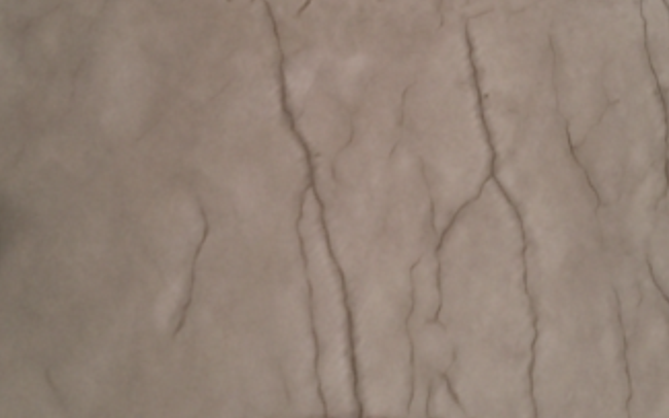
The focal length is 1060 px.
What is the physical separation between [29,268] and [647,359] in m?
0.189

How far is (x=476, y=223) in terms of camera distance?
32.7 centimetres

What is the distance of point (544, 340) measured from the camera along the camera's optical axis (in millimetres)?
325

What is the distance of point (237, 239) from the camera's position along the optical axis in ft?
0.978

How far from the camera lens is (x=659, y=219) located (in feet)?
1.155

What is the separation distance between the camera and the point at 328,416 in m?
0.295

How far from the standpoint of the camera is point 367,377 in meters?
0.302

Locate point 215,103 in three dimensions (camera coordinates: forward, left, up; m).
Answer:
(0.306, 0.035, 0.030)

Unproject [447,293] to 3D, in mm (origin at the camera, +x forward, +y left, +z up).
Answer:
(317, -33, -25)

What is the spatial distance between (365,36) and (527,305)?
0.096m

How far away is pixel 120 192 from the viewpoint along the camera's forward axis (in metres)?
0.289

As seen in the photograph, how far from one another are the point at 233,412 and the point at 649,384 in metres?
0.133

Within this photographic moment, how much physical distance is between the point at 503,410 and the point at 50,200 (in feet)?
0.467

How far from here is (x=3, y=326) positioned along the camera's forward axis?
0.270 m

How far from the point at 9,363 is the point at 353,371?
0.093 m

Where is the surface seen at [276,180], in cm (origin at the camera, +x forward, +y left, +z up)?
(30.7, 1.7, 0.8)

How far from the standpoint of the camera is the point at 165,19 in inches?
12.09
